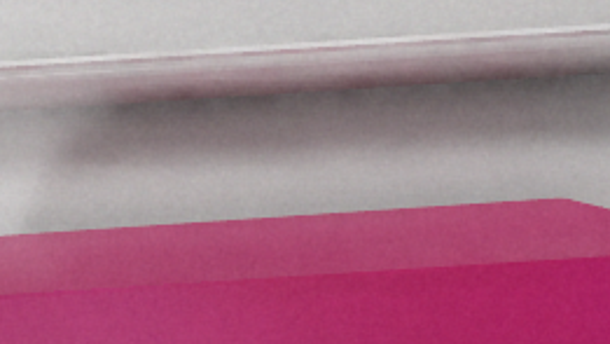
Is point x=421, y=45 farther from the camera than point x=487, y=251? Yes or no?
Yes.

What's the depth of point x=1, y=85 in this frame? Roughly is fine.
9 in.

Estimate the distance between the camera and point x=515, y=324. Roughly is fine.
6 in.

I'm wondering how far point x=515, y=324 is from point x=297, y=211. Roughly is fine.
3 in.

